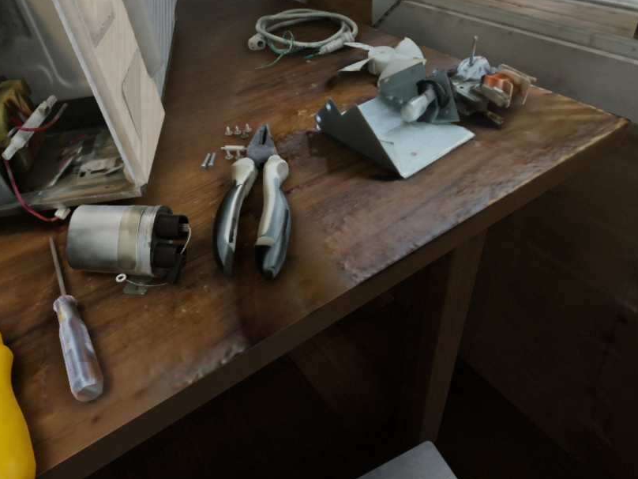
Can you tell how far the fan motor near (480, 81) is from the camera? [centimeters]
48.2 cm
i need the depth for the silver capacitor near (99, 230)
[centimeters]
33.9 cm
Find the real distance, not the image one, between the white power cord near (303, 14) and the yellow handled screwdriver near (5, 474). [centimeters]
67.3 cm
How far is the clear handled screwdriver near (82, 388) from where the picture was taken? [centimeters]
26.9 cm
